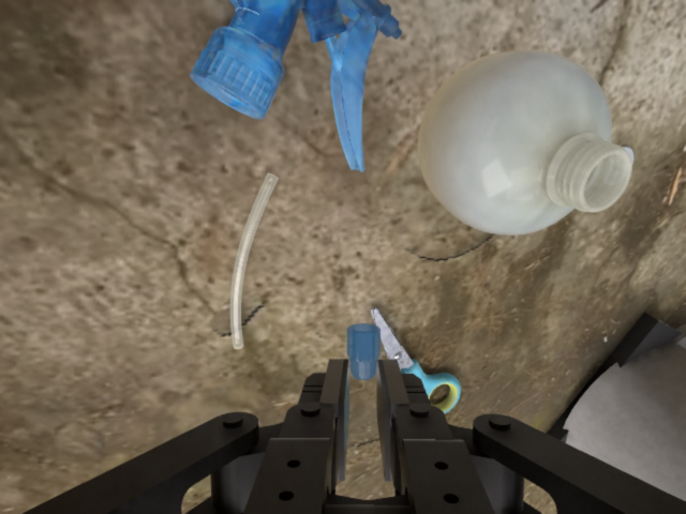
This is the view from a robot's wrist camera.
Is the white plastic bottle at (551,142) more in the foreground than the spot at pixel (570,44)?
Yes
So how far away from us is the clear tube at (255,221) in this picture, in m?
Close to 0.209 m.
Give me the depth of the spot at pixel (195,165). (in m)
0.194 m from the camera.
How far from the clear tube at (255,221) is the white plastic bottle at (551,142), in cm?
Around 12.8 cm, point to point.
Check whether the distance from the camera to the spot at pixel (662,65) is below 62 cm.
Yes
